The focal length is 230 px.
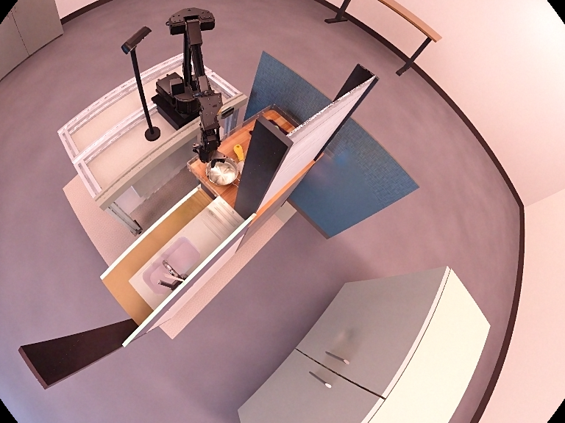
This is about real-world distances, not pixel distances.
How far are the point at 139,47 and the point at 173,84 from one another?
5.297 ft

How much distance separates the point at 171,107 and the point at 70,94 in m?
1.39

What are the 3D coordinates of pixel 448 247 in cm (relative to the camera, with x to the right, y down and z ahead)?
(136.4, 29.3, 157.0)

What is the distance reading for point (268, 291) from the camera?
3.616 ft

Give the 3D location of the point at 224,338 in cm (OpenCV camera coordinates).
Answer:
(-27.2, 60.2, 96.7)

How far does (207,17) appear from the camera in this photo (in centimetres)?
37.4

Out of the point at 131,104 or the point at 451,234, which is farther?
the point at 451,234

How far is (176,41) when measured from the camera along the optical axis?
152.2 cm

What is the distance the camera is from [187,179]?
117.3cm

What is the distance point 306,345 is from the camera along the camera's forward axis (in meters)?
0.94

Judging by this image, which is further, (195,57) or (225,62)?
(225,62)

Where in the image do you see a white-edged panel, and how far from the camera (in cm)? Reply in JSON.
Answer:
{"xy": [121, 257], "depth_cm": 58.3}

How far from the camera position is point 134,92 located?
29.36 inches

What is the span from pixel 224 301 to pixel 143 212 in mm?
609

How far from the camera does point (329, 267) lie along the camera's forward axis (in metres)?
1.23

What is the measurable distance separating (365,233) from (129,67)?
2.13 m

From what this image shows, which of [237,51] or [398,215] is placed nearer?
[398,215]

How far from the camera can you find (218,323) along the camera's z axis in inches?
38.78
